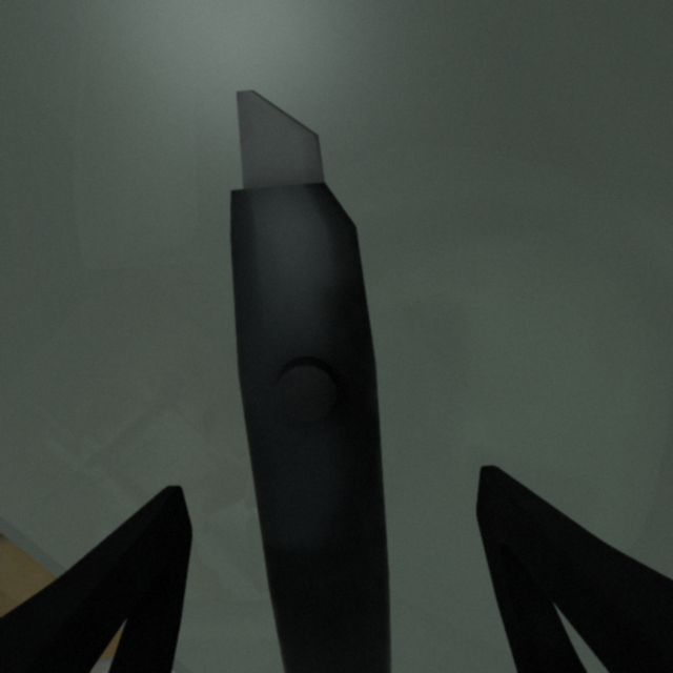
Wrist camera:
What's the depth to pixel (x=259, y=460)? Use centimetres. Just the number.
9.9
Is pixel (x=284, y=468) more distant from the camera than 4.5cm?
yep
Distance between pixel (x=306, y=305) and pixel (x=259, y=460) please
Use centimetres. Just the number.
3.3
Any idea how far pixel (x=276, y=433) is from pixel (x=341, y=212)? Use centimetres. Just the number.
4.3
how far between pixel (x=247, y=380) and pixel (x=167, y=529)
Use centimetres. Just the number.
3.1
